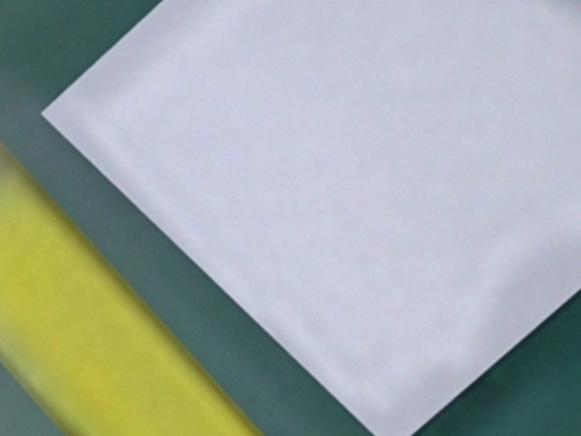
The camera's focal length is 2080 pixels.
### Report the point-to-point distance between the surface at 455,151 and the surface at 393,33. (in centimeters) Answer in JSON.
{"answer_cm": 2.1}

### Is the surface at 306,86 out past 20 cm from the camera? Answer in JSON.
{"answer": true}

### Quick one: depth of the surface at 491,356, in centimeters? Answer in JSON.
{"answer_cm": 31.5}

